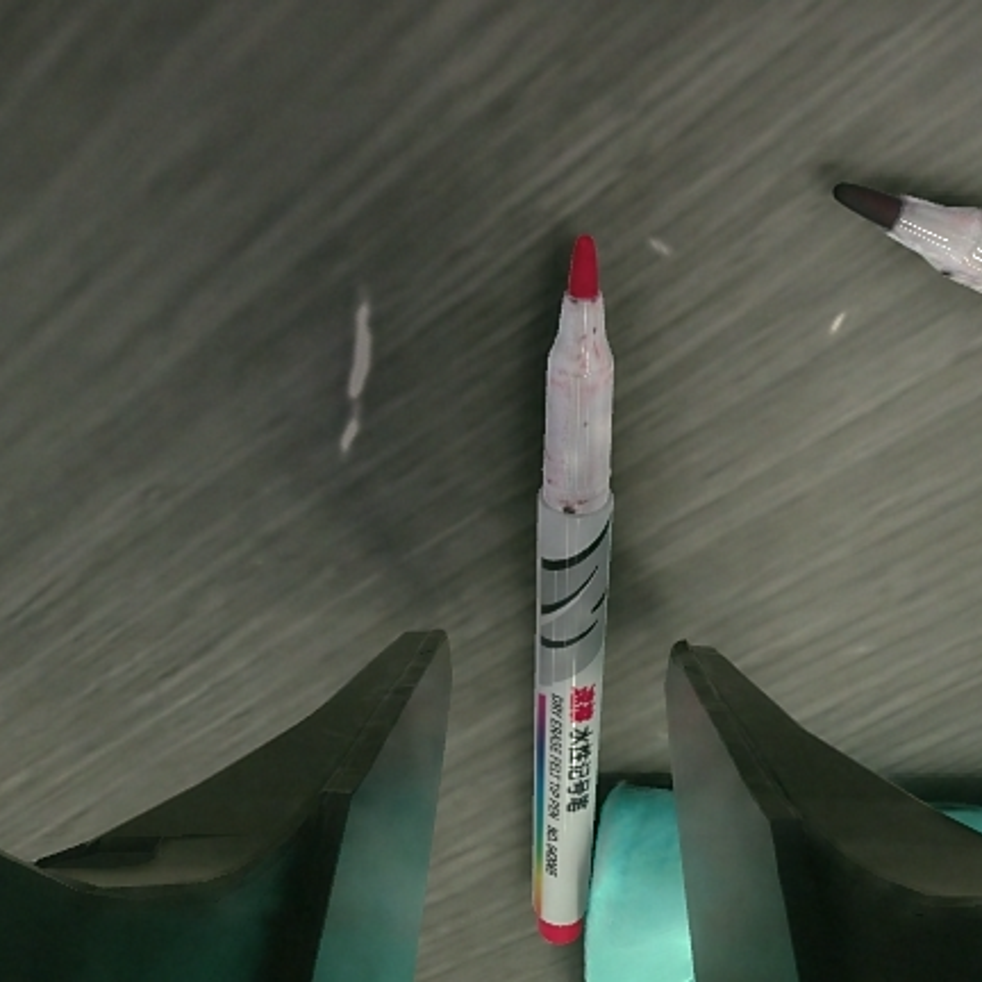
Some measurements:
Q1. how far the point at (462, 680) from gripper fingers
Use millimeters. Number only.
A1. 31

